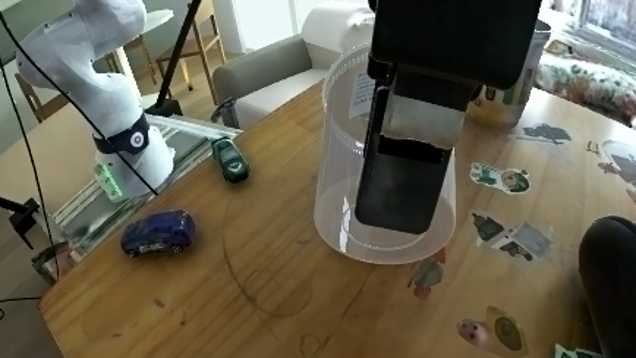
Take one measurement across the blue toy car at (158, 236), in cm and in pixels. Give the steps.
Real span ≈ 3.1 cm
Opposite edges: (155, 214), (160, 252)
Span in the image = √((160 − 155)² + (252 − 214)²) = 38 px
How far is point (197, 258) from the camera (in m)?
0.263
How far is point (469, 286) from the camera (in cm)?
21.7
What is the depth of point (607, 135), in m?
0.319
